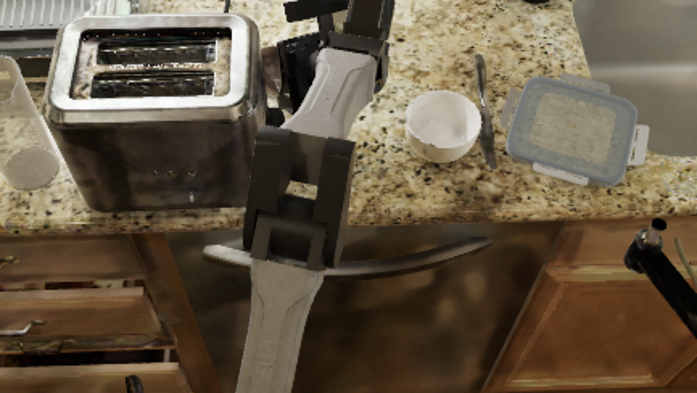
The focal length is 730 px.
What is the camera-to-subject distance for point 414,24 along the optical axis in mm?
1234

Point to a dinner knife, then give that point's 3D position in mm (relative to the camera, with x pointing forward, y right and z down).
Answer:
[478,62], at (1175, 206, -210)

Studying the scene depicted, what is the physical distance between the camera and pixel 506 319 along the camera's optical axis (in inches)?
53.55

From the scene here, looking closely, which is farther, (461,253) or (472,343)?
(472,343)

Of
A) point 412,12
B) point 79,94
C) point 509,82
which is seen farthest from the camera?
point 412,12

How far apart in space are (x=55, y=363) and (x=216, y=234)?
0.692 m

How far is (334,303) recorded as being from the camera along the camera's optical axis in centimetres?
128.1

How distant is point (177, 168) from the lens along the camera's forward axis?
922 millimetres

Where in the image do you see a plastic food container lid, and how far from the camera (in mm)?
(557, 108), 1119 mm

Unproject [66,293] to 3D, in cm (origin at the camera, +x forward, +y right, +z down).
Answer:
(115.3, -44.9, 15.6)

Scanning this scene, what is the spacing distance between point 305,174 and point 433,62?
0.543 m

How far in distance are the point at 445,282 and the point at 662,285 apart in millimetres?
559

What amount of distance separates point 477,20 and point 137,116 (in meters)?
0.635

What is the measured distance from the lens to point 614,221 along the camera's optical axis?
1099 mm

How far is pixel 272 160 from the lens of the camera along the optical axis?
66.9 cm

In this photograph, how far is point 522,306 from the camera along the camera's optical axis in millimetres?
1351

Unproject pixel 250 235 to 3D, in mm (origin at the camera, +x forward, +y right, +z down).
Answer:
(686, -92, 38)

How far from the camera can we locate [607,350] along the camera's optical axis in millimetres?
1524

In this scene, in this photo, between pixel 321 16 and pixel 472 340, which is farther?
pixel 472 340
